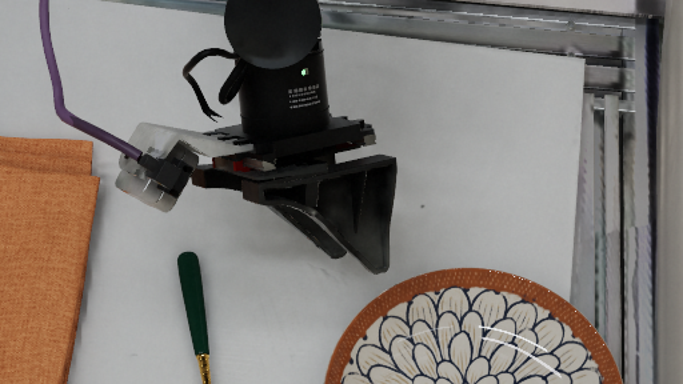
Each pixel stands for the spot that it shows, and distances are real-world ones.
The direct distance between the spot at pixel (334, 84) and the spot at pixel (95, 364) works out to 29 cm.
The direct distance between the spot at pixel (163, 266) and the spot at pixel (355, 340) works out to 16 cm.
The direct distance between the spot at pixel (624, 238) and the spot at pixel (299, 63) works out to 34 cm.
The depth of the spot at pixel (334, 84) is 132 cm.
The spot at pixel (163, 266) has a depth from the camera of 123 cm.
The spot at pixel (299, 63) appears at a camera distance of 107 cm.
From the look of it, the spot at pixel (95, 364) is 119 cm from the camera.
The distance between the lens and the spot at pixel (624, 238) is 128 cm.
